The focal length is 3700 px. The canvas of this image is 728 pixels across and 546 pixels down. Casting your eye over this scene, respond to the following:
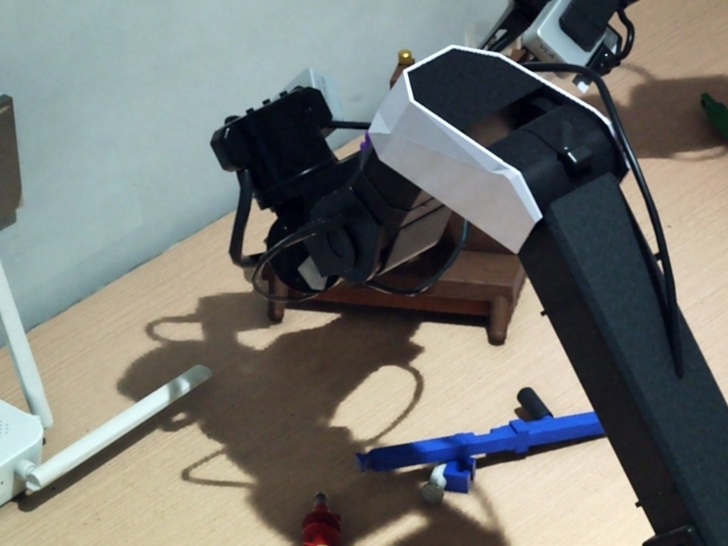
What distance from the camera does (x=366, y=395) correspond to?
2.490 m

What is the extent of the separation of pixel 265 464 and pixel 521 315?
24.1 centimetres

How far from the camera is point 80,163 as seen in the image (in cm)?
256.0

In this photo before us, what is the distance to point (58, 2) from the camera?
2.489m

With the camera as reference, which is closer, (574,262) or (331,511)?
(574,262)

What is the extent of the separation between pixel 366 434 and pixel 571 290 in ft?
1.322

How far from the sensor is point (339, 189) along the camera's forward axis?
7.396 feet

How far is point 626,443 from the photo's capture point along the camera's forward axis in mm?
2093

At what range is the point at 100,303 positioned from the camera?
102.47 inches

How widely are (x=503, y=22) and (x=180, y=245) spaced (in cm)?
29.6

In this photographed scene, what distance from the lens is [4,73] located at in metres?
2.473

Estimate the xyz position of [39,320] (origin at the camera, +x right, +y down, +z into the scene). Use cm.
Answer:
(-22.7, 3.3, 258.4)

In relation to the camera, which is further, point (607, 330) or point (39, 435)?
point (39, 435)

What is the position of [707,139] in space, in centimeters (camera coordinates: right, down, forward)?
(25.6, -10.0, 275.3)

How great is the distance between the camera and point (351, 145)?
2771 millimetres

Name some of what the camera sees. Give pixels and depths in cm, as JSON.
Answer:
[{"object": "blue grey slider", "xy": [456, 482], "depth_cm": 238.6}]

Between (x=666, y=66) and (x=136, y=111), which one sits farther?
(x=666, y=66)

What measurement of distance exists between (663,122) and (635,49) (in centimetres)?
11.5
